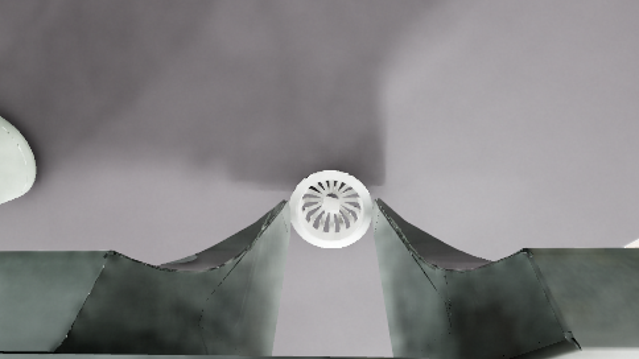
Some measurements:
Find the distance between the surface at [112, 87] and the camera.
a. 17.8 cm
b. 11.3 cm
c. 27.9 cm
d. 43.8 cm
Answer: a
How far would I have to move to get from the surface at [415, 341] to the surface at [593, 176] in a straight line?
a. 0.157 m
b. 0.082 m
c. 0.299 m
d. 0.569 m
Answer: a
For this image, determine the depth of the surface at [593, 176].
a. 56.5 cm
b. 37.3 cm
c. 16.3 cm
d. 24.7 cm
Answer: c
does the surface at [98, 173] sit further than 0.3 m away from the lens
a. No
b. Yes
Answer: a
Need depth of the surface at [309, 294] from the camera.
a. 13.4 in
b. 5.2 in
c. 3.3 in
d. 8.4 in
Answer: d
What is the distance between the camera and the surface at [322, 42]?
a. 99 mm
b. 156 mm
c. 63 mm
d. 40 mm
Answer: b
